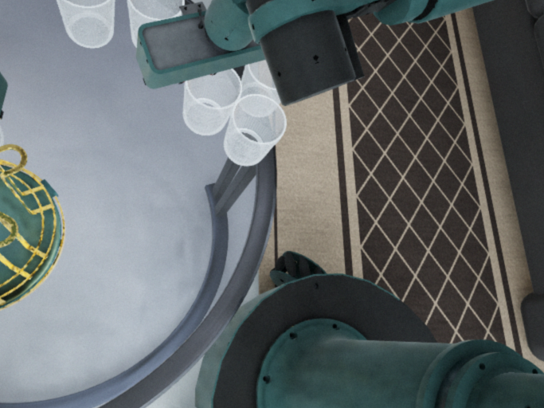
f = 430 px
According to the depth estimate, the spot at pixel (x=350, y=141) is 4.2 ft from the camera.
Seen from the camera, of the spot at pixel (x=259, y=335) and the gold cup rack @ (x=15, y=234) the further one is the spot at pixel (x=259, y=335).
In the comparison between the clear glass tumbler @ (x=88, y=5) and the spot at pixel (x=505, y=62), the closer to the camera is the clear glass tumbler @ (x=88, y=5).
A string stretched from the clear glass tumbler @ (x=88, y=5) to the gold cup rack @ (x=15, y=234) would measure 1.4 ft.
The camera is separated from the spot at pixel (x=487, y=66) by 4.8 ft.
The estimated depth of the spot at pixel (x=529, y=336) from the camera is 4.0 ft.
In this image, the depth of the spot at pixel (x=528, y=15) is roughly 4.3 ft.
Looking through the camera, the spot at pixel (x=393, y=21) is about 1.0 ft away.
